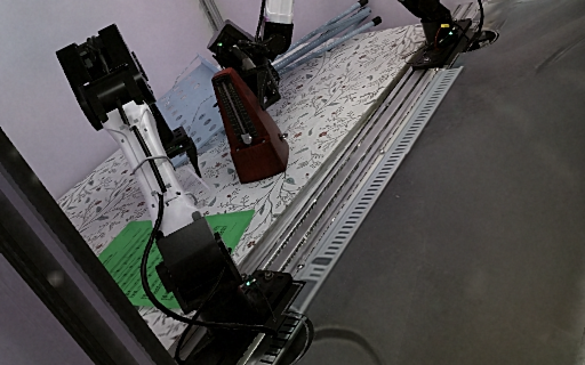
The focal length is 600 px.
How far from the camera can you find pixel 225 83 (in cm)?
105.5

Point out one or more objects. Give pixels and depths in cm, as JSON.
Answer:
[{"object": "dark red metronome", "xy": [245, 128], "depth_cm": 108.6}, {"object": "green music sheet", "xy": [235, 240], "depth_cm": 97.1}]

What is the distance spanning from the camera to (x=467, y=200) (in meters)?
0.820

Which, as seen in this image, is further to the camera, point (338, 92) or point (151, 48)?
point (151, 48)

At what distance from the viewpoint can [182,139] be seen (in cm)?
111.2

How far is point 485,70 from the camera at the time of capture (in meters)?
1.112

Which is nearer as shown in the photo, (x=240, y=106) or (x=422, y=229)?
(x=422, y=229)

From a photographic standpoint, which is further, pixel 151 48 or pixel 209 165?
pixel 151 48

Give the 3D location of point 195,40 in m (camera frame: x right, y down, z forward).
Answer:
(-0.293, -0.432, 1.831)

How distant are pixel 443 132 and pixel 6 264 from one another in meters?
0.759

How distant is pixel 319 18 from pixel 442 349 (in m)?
1.226

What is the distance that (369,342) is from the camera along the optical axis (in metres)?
0.680

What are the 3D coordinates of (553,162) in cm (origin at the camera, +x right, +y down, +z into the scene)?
(35.1, -2.7, 81.1)

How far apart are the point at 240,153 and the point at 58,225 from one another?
778 millimetres

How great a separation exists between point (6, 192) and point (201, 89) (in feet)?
4.067

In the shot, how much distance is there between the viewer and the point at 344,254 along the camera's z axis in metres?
0.825

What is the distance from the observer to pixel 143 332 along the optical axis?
14.08 inches

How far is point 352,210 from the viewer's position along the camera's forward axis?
35.63 inches
